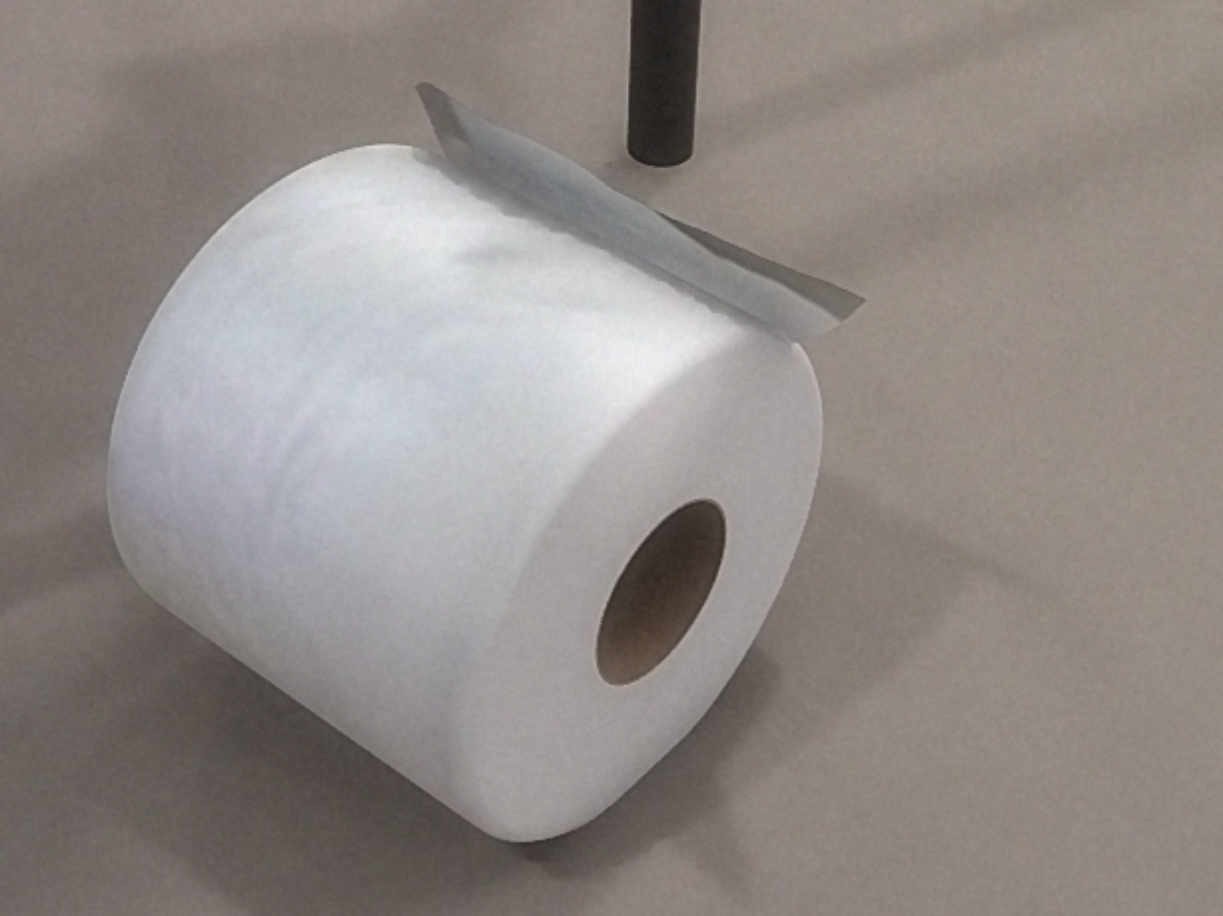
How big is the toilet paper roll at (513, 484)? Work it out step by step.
Actual span ≈ 14.7 cm
Endpoints: (158, 307), (768, 612)
Apparent span = √((768 − 158)² + (612 − 307)²) = 682 px
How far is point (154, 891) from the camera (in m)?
0.390
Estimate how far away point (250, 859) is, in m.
0.398
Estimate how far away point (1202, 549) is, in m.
0.505
